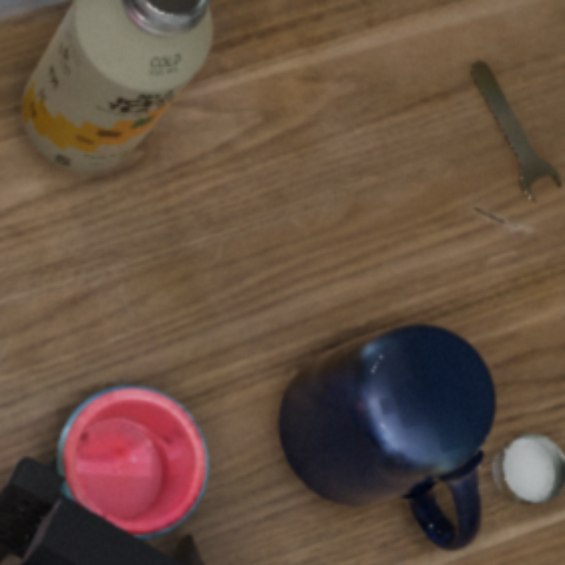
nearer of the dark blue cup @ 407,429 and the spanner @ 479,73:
the dark blue cup
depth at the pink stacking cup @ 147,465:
89.7 centimeters
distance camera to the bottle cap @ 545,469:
97.5 centimeters
